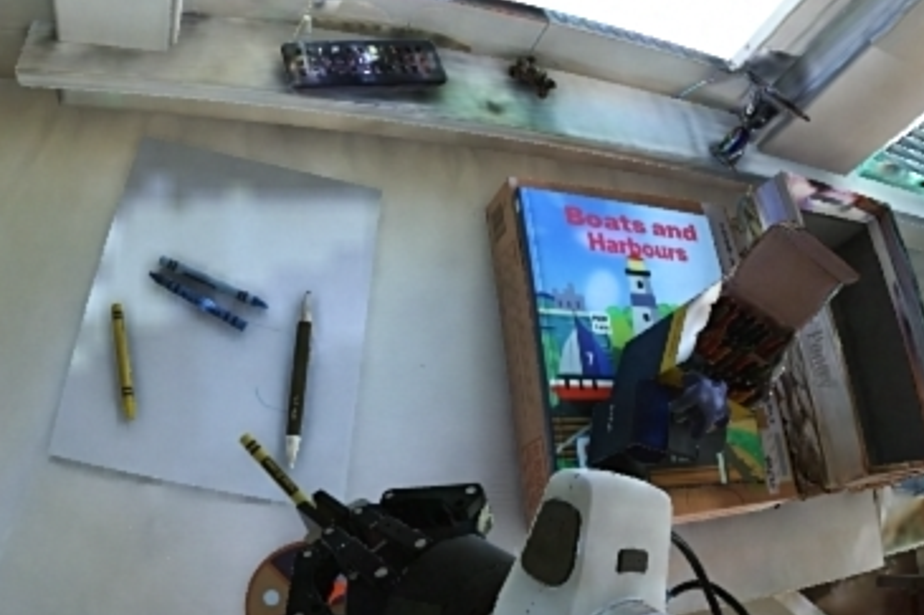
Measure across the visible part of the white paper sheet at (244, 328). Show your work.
Actual size ≈ 21.5 cm
Edge pixels: (91, 294), (361, 354)
Apparent size = √((361 − 91)² + (354 − 294)²) = 277 px
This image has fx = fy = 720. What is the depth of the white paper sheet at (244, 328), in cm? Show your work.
Depth = focal length × actual size / apparent size = 720 × 21.5 / 277 = 55.9 cm
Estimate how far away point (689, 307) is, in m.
0.47
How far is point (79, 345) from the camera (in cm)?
49.2
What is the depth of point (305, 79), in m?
0.54
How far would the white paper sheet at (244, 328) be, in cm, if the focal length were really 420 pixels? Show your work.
Depth = focal length × actual size / apparent size = 420 × 21.5 / 277 = 32.6 cm
